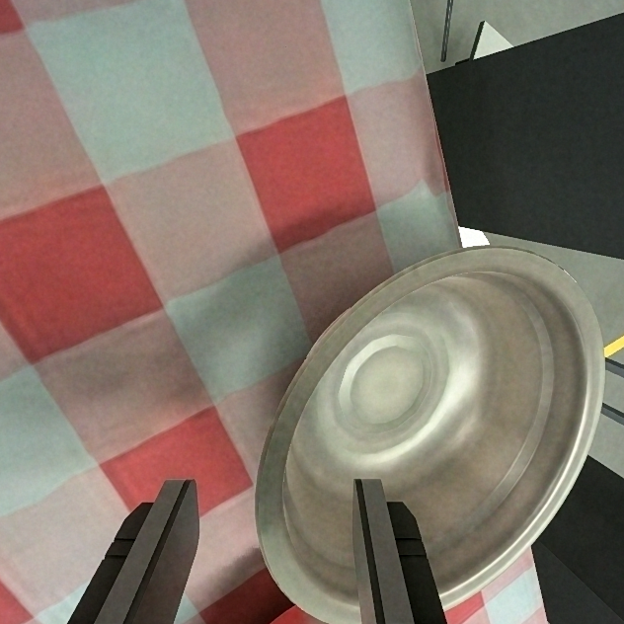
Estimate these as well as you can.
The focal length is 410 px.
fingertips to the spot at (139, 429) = 5.9 cm
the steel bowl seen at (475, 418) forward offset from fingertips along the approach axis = 7.6 cm
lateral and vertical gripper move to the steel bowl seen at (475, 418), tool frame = right: 8.2 cm, down: 2.1 cm
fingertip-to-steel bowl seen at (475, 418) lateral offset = right: 8.2 cm
